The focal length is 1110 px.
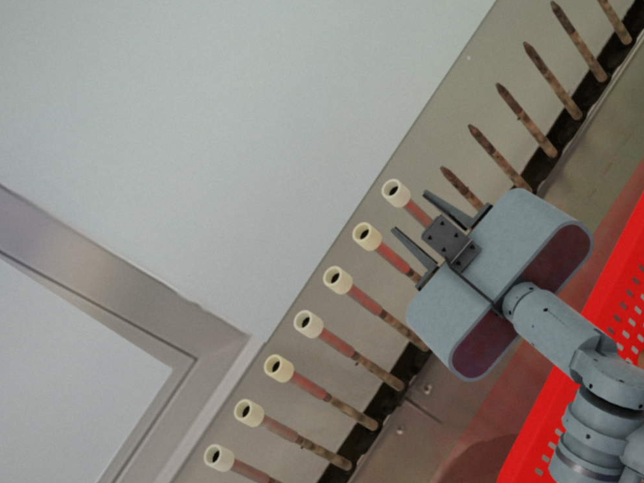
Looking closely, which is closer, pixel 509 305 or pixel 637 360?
pixel 509 305

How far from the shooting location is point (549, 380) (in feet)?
3.568

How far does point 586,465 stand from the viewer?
786 millimetres

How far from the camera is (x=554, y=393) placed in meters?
1.078

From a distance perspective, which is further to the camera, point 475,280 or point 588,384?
point 475,280

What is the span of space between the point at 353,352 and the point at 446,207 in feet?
0.655

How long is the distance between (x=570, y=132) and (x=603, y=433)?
0.525 metres

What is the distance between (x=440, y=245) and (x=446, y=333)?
0.081 metres

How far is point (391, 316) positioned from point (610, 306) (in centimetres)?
21.8

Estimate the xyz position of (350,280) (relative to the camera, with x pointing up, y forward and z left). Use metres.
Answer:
(-0.038, 1.076, -0.027)

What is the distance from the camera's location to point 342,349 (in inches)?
43.77

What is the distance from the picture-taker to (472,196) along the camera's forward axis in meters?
1.157

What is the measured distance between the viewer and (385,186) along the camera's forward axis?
42.69 inches

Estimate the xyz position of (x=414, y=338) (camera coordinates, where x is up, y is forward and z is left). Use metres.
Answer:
(-0.103, 1.183, -0.098)

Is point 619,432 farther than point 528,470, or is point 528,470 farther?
point 528,470

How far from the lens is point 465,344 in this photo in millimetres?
897

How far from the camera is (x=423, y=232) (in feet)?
3.134

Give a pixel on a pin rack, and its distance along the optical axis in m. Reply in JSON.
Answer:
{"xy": [599, 82], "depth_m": 1.235}
